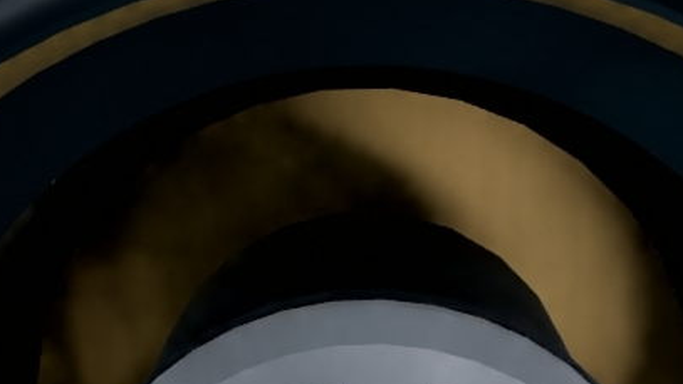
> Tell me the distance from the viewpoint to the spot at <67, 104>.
Approximately 0.137 metres.
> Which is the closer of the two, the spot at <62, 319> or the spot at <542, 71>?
The spot at <542, 71> is nearer.
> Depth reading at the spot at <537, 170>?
Depth: 0.204 metres.
